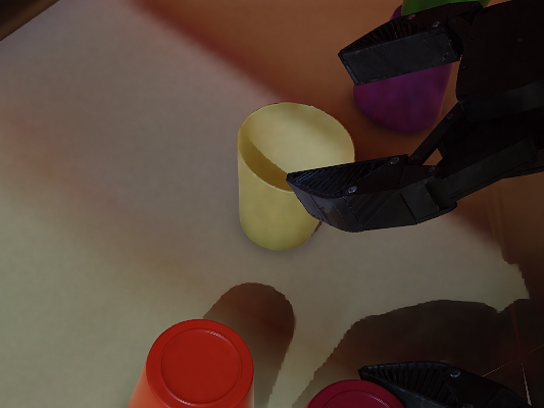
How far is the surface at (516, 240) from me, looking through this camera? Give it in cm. roughly 56.0 cm
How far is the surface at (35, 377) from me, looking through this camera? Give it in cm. roughly 44.3 cm
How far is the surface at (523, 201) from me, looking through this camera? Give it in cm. roughly 58.4 cm
